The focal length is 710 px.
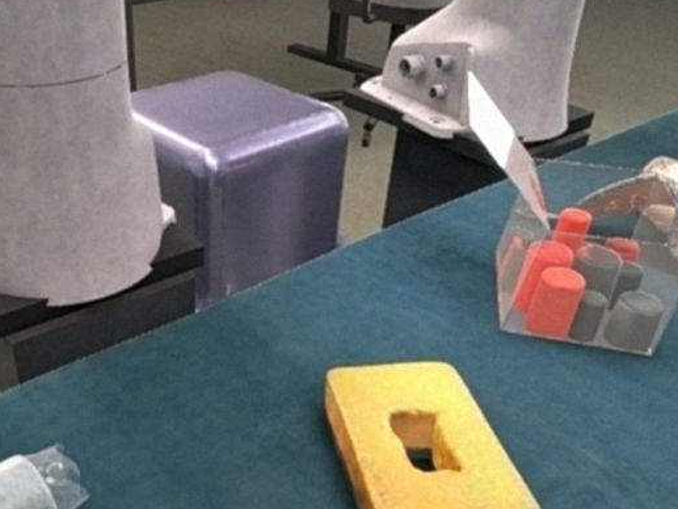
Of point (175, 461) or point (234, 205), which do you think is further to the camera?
point (234, 205)

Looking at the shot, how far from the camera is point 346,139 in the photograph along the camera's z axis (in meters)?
0.758

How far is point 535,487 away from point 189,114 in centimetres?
48.4

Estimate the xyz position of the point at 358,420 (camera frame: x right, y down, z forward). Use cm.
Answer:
(0.9, 8.2, 35.2)

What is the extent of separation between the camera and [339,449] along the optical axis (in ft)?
1.216

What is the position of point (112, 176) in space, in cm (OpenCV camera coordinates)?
(-14.4, -5.0, 44.0)

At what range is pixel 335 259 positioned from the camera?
54.7 cm

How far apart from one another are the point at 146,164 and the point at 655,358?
1.145ft

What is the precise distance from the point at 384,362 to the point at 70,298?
0.205 meters

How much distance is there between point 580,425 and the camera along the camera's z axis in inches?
16.43

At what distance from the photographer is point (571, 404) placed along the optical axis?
0.432 metres

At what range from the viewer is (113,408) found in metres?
0.381

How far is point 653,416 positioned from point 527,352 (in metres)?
0.075

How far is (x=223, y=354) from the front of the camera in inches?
17.08

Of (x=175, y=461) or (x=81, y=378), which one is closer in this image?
(x=175, y=461)

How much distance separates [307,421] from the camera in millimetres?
392

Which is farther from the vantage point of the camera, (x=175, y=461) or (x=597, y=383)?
(x=597, y=383)
